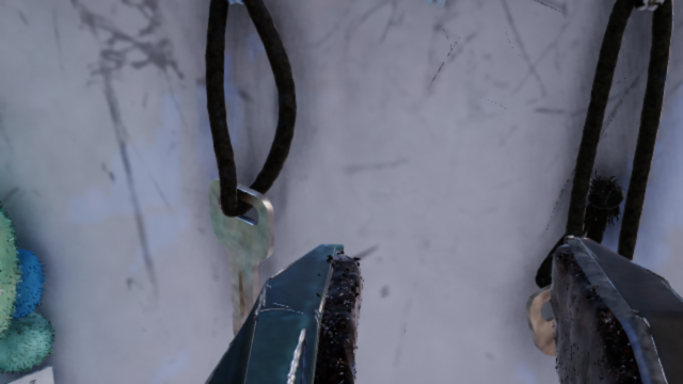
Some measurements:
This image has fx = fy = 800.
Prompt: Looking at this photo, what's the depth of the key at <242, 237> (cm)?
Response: Somewhere near 19.2 centimeters.

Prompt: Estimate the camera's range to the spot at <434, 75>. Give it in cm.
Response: Around 19.0 centimeters.

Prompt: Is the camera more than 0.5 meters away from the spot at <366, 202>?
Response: Nope.

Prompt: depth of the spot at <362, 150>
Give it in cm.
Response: The spot at <362, 150> sits about 20.1 centimeters away.

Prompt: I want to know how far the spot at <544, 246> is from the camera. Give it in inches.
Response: Estimated at 8.2 inches.

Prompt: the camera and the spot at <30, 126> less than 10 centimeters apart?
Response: Nope.

